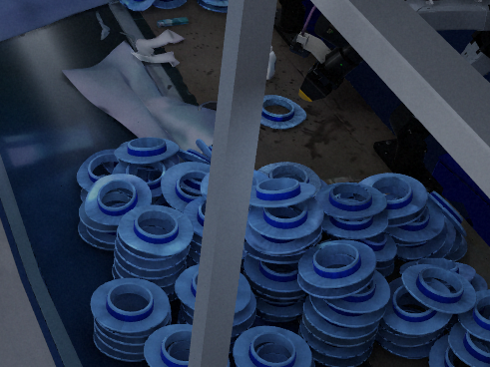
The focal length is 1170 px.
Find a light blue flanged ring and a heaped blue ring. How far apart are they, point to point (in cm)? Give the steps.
Light blue flanged ring: pixel (294, 118), depth ~ 267.6 cm
Heaped blue ring: pixel (140, 197), depth ~ 224.5 cm
Gap in the image plane ~ 36.6 cm
Depth gap = 267.6 - 224.5 = 43.1 cm
Straight-line distance = sqrt(gap in the image plane**2 + depth gap**2) = sqrt(36.6**2 + 43.1**2) = 56.5 cm
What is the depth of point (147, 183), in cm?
227.9
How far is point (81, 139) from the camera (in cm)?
254.7
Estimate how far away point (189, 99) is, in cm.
271.7
